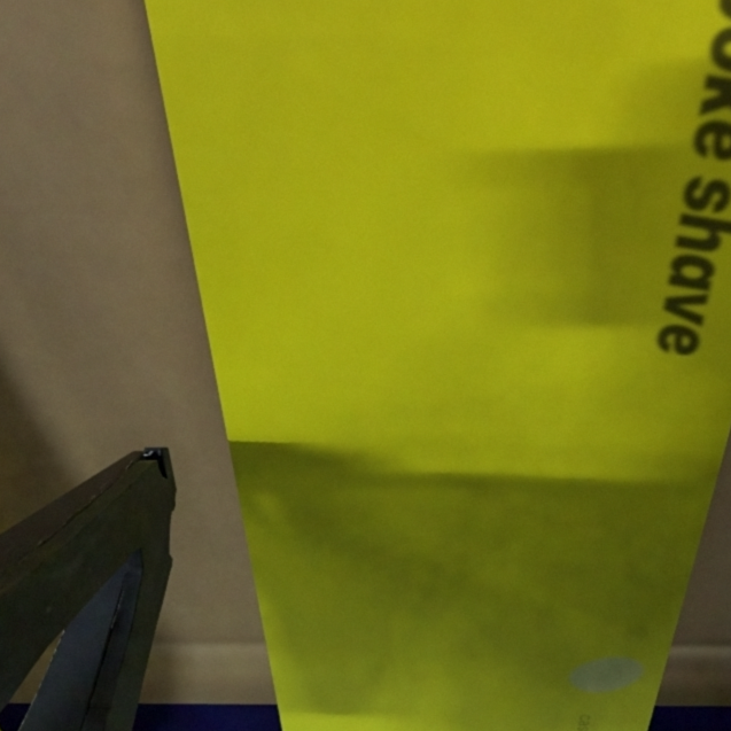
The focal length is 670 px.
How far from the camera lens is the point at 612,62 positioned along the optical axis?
0.070m

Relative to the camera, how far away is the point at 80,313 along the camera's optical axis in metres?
0.118

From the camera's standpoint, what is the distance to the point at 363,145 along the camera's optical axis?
0.259 ft

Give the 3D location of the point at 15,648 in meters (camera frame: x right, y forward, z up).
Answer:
(-0.032, 0.067, -0.025)

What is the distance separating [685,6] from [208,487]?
12.6 cm

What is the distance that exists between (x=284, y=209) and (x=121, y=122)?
2.9 centimetres

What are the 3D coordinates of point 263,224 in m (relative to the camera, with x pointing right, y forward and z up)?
(-0.013, 0.086, 0.019)

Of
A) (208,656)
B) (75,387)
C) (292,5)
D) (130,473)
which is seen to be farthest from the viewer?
(208,656)

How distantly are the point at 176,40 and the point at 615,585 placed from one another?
10.7 cm

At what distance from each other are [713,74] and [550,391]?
0.047m

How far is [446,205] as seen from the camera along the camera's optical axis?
0.082 metres

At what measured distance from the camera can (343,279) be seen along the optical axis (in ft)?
0.295

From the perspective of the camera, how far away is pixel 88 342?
12.3 centimetres

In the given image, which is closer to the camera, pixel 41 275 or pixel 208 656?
pixel 41 275

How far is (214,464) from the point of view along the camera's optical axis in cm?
14.5

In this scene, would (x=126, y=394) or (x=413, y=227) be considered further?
(x=126, y=394)

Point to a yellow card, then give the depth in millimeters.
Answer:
(539,218), 82 millimeters

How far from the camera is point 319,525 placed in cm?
11.7
